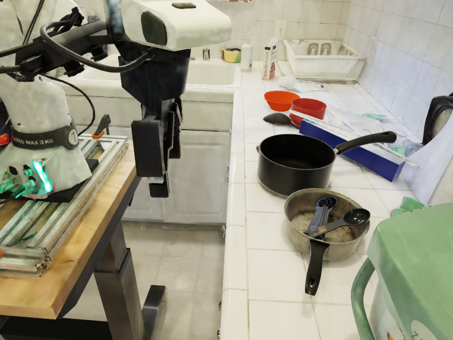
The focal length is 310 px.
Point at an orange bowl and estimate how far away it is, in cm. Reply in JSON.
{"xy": [273, 98], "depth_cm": 125.9}
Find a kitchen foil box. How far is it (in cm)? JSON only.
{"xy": [381, 162], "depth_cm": 80.4}
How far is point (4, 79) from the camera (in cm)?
55.1
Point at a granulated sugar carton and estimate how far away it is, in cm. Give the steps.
Position in the image: (267, 75)
Opposite edges: (268, 80), (271, 38)
Size in pixels = √((271 - 268)² + (80 - 38)²) = 42 px
True size ≈ 21.0 cm
Depth = focal length · true size / size in pixels = 310 · 21.0 / 42 = 155.0 cm
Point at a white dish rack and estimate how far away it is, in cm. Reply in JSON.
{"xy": [298, 48], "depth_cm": 178.2}
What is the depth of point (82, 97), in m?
1.47
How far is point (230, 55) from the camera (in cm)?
181.2
